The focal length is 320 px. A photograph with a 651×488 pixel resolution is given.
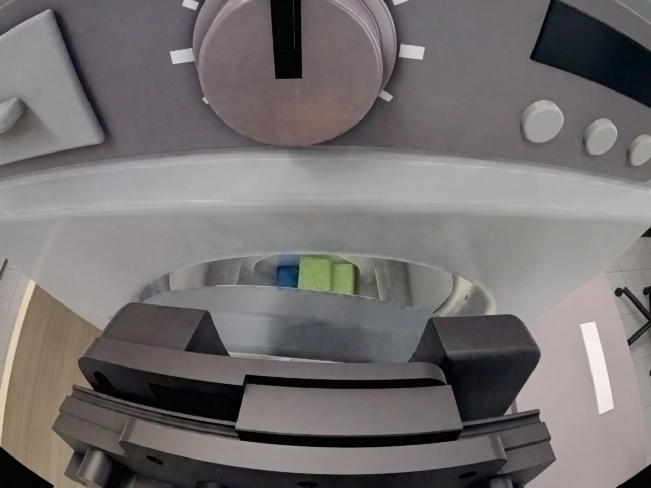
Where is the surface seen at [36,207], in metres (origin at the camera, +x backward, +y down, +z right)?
(-0.097, -0.016, -0.123)

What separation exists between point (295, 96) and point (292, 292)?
0.083m

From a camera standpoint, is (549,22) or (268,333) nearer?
(549,22)

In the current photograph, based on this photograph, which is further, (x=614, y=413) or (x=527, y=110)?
(x=614, y=413)

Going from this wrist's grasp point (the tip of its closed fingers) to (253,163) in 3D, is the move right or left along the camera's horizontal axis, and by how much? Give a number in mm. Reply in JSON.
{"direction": "left", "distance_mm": 23}

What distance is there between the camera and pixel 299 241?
116 mm

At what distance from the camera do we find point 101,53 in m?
0.063

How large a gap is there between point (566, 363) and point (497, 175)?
71.0 cm

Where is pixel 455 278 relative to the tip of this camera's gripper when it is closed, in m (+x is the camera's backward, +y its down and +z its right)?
(-0.055, -0.038, 0.092)

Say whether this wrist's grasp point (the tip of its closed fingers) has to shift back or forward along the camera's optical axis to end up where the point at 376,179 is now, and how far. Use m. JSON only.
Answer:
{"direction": "back", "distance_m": 0.055}

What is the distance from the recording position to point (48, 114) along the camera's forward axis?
70 mm

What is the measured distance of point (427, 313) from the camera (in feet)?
0.462

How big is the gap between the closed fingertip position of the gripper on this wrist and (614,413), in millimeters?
818

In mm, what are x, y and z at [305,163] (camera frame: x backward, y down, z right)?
(-103, -26, -7)

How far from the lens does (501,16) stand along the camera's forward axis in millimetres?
58

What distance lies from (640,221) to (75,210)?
0.255 metres

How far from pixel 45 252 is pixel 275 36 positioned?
0.158m

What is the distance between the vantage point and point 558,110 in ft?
0.250

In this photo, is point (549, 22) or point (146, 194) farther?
point (146, 194)

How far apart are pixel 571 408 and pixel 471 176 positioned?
71.8 centimetres

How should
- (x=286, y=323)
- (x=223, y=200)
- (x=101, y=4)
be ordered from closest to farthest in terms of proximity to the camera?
(x=101, y=4) < (x=223, y=200) < (x=286, y=323)

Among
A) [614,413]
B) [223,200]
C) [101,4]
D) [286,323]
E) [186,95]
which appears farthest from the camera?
[614,413]

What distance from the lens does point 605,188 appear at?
10.7 centimetres

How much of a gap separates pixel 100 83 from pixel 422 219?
0.113 m

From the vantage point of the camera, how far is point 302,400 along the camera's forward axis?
39 millimetres

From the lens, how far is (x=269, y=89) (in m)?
0.061

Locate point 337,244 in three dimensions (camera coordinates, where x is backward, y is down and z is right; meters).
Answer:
(-0.118, 0.000, 0.004)
